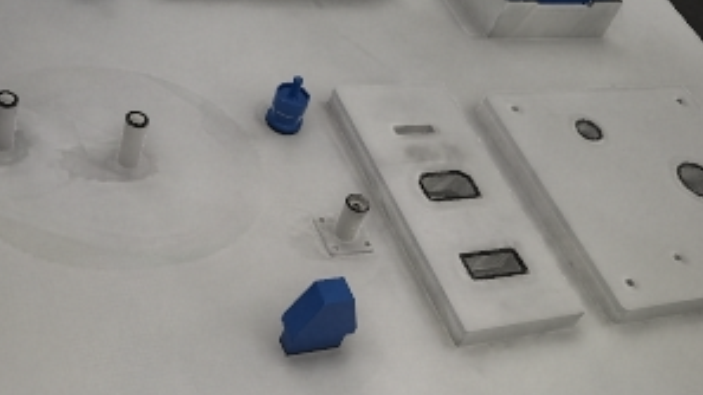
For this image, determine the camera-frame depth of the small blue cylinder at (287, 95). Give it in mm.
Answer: 387 millimetres
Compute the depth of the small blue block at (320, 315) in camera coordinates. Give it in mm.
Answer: 311 millimetres
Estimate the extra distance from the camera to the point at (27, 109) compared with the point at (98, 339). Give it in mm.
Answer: 54 millimetres
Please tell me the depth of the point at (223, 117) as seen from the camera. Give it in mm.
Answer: 390 millimetres
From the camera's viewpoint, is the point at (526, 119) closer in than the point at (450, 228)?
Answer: nope
